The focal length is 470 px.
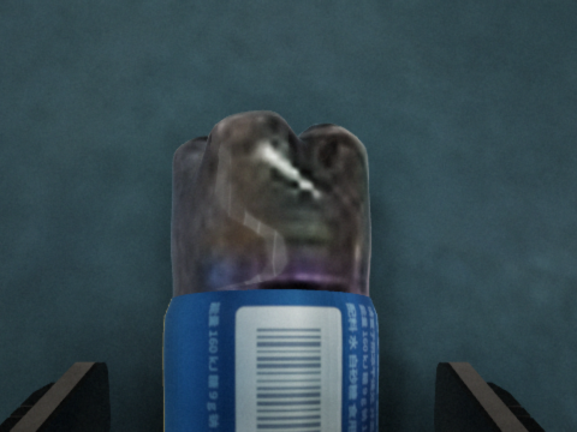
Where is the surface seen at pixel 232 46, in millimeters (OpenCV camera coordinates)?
(-23, -69, 191)

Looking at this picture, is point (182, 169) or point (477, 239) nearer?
point (182, 169)

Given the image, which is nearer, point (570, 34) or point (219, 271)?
point (219, 271)

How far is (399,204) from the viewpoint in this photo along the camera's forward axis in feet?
0.568

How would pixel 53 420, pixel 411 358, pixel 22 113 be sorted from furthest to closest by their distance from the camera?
pixel 22 113, pixel 411 358, pixel 53 420

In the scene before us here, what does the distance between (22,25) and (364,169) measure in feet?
0.521

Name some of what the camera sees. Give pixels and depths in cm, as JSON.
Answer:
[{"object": "small soda bottle", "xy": [268, 306], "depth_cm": 10.4}]

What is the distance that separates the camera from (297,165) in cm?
11.5

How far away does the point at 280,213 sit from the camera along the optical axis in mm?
110

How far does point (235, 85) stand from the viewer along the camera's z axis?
0.186 m

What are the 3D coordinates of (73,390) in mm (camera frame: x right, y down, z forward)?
(-48, 39, 104)

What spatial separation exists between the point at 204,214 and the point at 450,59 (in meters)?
0.131

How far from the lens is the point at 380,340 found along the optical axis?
159 millimetres

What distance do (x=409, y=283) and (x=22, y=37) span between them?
18.0 cm

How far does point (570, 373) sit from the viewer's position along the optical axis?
0.517 ft

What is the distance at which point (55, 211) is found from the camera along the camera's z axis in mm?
170

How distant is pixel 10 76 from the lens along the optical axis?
0.185 metres

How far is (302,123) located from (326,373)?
10.6 cm
